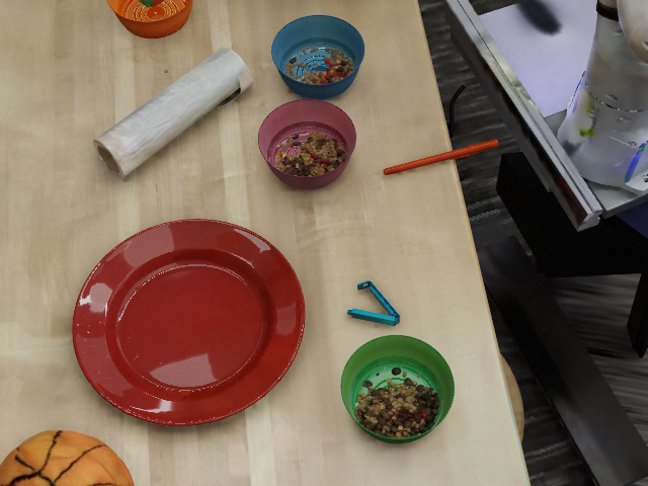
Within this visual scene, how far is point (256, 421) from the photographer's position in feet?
3.819

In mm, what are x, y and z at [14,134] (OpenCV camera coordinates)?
(-394, -139, 1377)

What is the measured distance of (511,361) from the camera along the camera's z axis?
7.381 feet

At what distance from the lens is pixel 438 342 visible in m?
1.209

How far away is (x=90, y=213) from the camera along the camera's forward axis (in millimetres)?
1311

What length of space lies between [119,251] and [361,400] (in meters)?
0.331

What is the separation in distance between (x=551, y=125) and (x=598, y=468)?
78.6 centimetres

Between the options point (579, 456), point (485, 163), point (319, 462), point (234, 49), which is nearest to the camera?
point (319, 462)

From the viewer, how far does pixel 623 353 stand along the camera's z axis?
7.385 ft

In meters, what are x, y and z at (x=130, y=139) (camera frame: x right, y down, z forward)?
(-0.234, -0.125, 1.304)

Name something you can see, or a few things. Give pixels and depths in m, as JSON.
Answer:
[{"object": "whitish roll", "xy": [188, 94], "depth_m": 1.337}, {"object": "blue bowl", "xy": [297, 36], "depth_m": 1.424}, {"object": "red plate", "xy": [179, 299], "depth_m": 1.240}, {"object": "pink bowl", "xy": [341, 124], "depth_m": 1.338}, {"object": "green bowl", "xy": [412, 348], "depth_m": 1.172}]

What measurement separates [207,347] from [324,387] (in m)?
0.139

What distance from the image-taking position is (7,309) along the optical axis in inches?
48.94

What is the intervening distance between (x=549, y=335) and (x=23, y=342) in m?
1.258

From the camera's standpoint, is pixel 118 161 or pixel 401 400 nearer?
pixel 401 400

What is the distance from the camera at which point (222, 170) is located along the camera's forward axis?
1341 mm

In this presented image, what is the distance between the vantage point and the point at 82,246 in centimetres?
128.6

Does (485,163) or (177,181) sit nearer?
(177,181)
